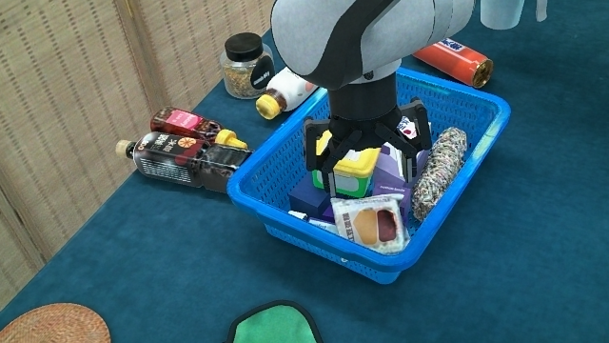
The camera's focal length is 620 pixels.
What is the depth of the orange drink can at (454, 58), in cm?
99.6
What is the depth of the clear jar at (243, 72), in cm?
107.6
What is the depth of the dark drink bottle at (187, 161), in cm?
93.7
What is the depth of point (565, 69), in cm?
107.2
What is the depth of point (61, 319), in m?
0.789
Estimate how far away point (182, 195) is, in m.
0.937
